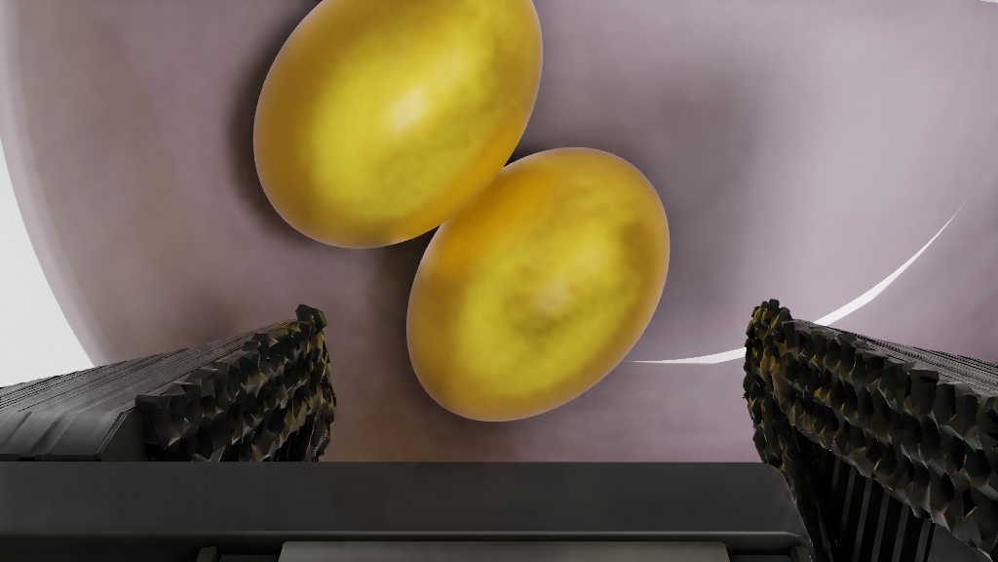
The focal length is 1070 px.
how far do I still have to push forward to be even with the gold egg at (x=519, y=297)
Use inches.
1.1 inches

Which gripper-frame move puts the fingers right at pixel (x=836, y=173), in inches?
2.5 inches to the right, 0.1 inches up and 2.8 inches forward

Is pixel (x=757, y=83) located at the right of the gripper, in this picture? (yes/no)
Yes

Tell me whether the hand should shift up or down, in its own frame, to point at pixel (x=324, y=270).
Down

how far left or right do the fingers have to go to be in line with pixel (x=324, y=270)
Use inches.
1.7 inches to the left

